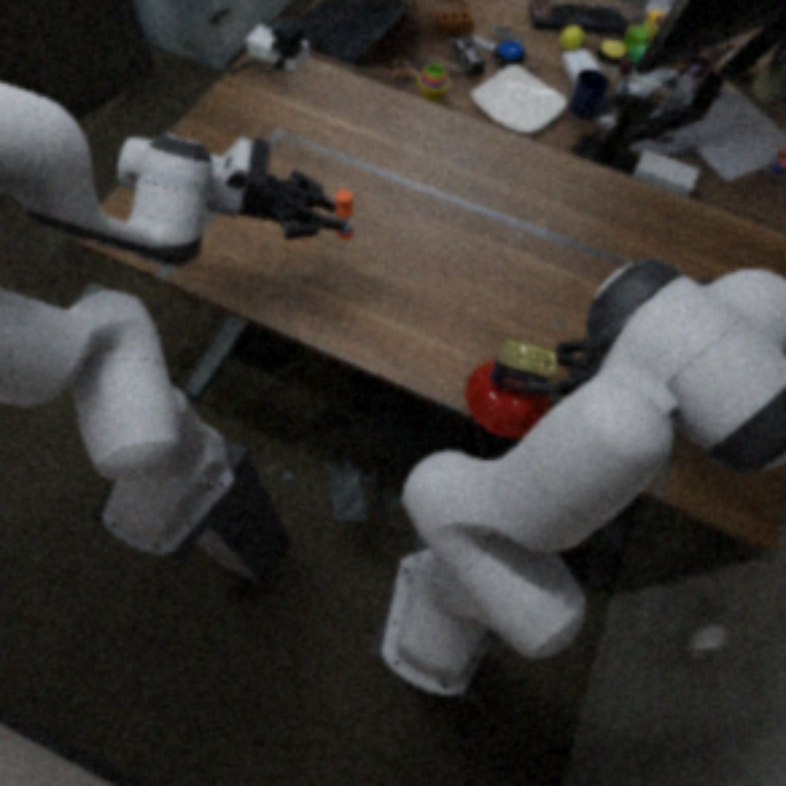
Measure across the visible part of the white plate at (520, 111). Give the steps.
Actual size ≈ 19.9 cm
Edges: (489, 80), (549, 120)
Size in pixels = √((549 - 489)² + (120 - 80)²) = 72 px
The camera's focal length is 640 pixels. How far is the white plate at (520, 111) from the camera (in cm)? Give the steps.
Depth = focal length · actual size / size in pixels = 640 · 19.9 / 72 = 176.9 cm
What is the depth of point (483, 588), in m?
0.699
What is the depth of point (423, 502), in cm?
73.4
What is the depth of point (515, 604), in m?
0.682
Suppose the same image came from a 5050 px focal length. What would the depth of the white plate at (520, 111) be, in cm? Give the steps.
Depth = focal length · actual size / size in pixels = 5050 · 19.9 / 72 = 1395.8 cm
